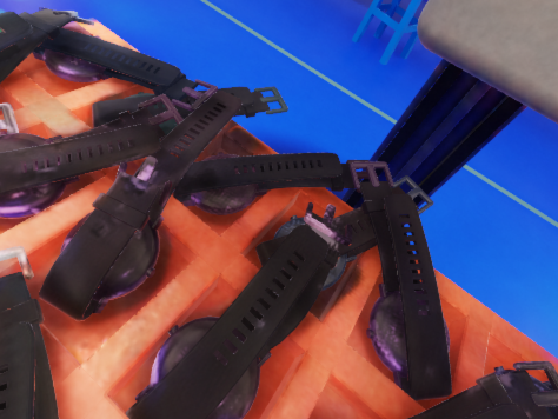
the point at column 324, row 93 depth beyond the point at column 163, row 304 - 1.492 m
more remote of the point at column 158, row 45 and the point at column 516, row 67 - the point at column 158, row 45
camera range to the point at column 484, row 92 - 0.323 m
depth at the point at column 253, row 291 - 0.144 m
